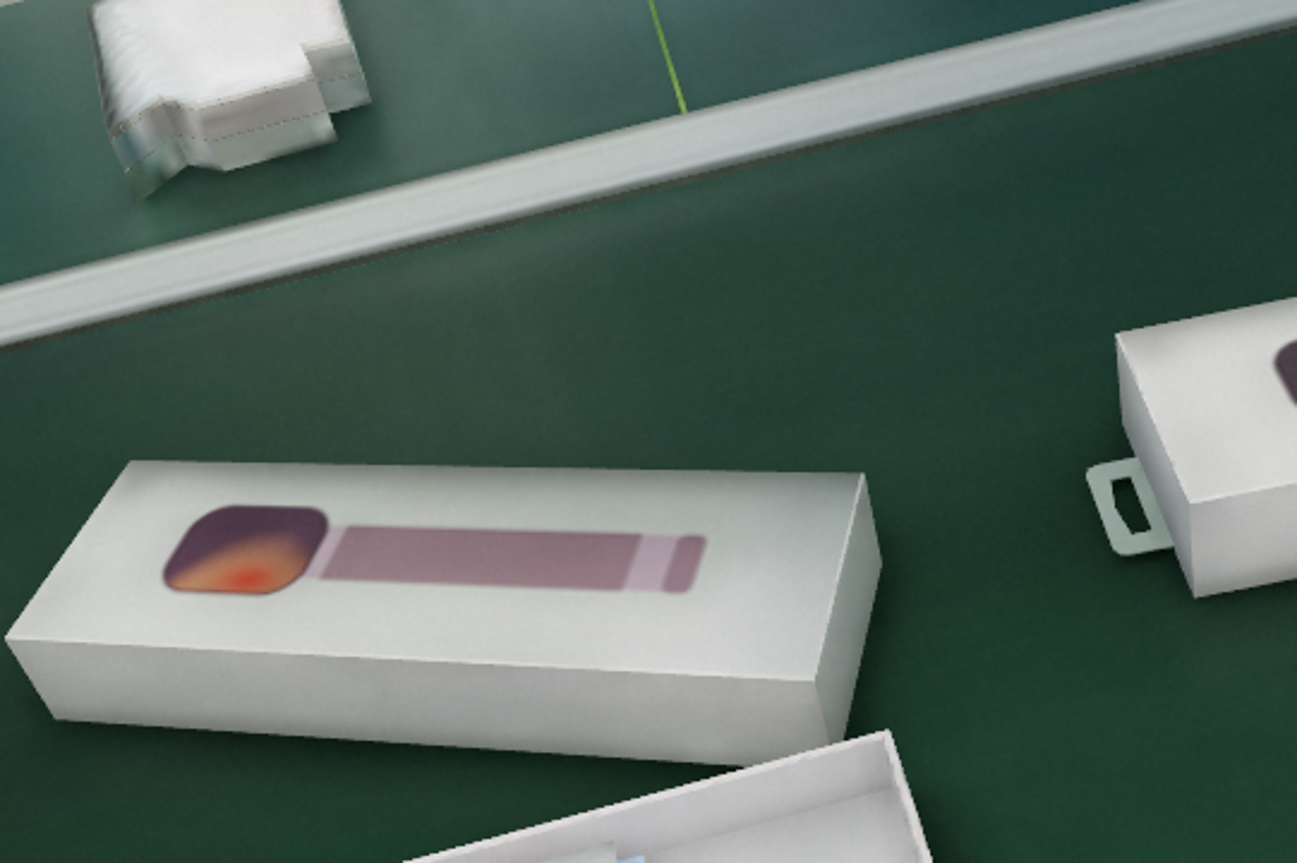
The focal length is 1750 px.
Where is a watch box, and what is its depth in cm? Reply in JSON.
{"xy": [698, 622], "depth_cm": 45.3}
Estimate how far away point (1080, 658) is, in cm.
46.8
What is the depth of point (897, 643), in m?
0.484
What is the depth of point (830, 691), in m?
0.446
